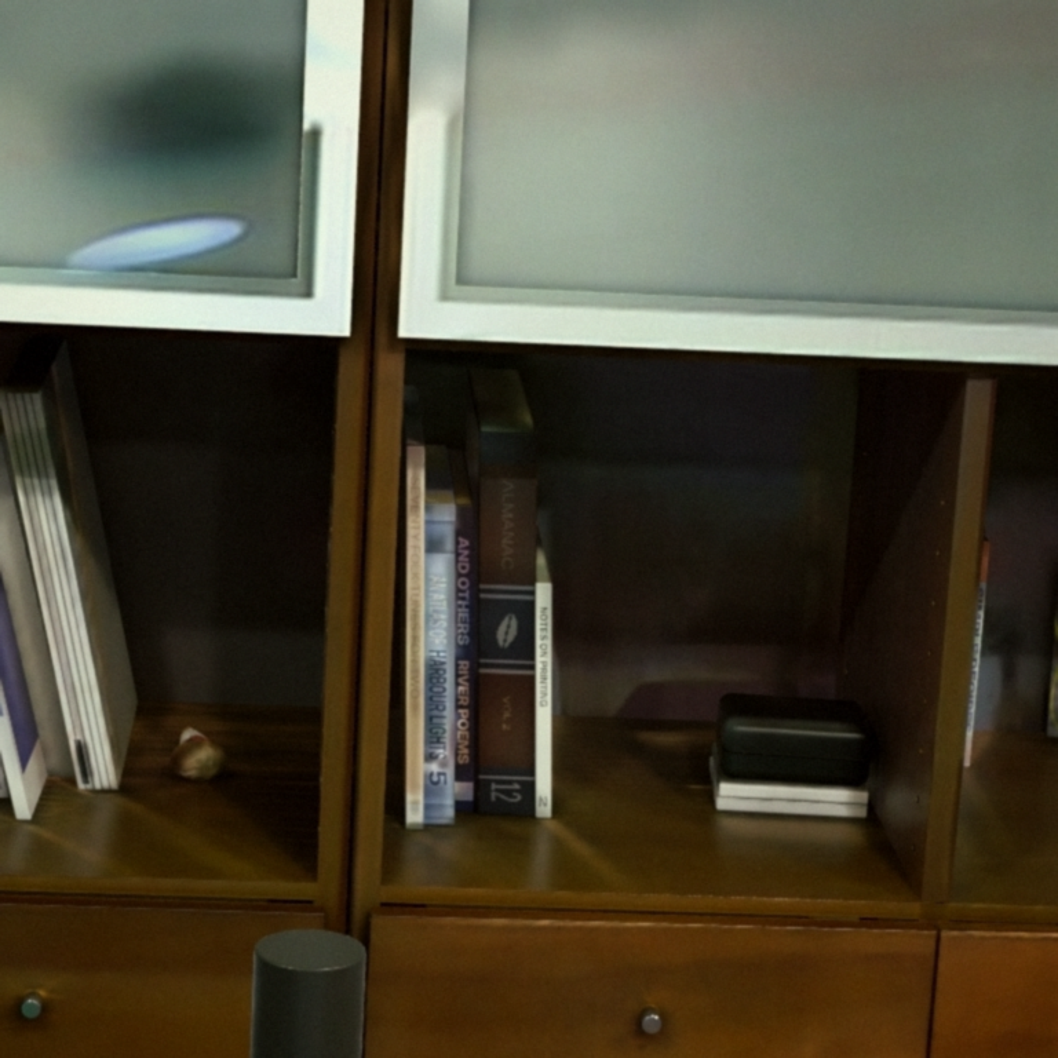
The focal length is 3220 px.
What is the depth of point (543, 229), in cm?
187.6
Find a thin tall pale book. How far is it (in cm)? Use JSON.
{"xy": [415, 623], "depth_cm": 205.2}
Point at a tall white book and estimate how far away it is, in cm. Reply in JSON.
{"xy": [88, 666], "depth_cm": 210.7}
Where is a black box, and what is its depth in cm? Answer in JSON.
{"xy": [766, 729], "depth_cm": 214.5}
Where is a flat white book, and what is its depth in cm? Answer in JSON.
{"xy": [850, 796], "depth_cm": 215.1}
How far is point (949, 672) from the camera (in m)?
1.97
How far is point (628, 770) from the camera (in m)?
2.23
